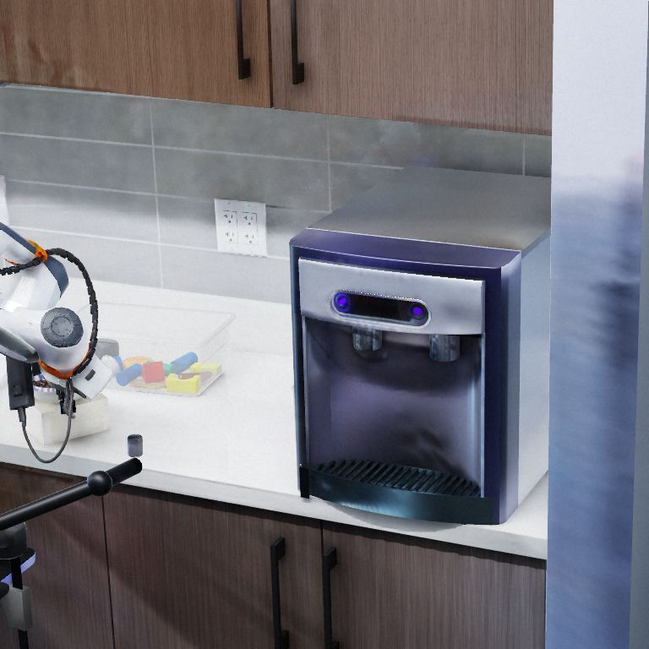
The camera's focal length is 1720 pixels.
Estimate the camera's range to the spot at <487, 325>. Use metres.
2.65 meters
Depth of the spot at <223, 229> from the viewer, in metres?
3.51 meters
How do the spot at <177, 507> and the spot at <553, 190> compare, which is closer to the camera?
the spot at <553, 190>
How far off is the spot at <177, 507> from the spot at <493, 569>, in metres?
0.59 meters
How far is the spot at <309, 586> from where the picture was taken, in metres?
2.97 meters
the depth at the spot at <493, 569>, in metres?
2.79 meters
